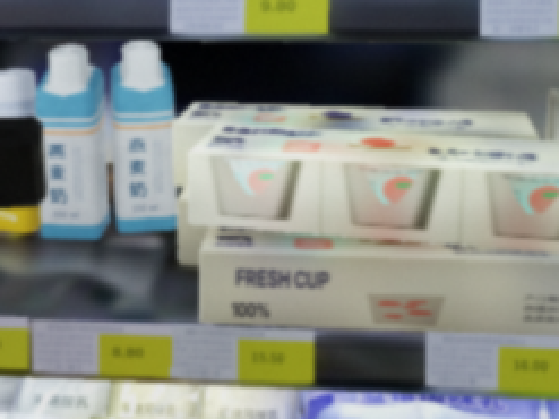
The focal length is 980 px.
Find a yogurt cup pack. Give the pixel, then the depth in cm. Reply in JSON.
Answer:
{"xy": [474, 277], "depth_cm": 63.0}

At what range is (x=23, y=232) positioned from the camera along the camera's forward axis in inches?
31.73

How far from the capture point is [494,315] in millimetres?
638

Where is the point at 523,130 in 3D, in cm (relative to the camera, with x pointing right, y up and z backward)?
(17.7, 5.9, -72.4)

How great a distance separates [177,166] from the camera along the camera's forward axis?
2.477 feet

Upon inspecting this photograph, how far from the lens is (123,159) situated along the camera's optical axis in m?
0.792

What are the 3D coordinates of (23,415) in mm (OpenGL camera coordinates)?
(-209, -167, -805)

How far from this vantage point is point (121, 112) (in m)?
0.779

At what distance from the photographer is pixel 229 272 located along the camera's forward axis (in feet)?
2.090

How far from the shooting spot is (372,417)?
2.574ft

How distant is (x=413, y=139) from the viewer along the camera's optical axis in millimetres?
697
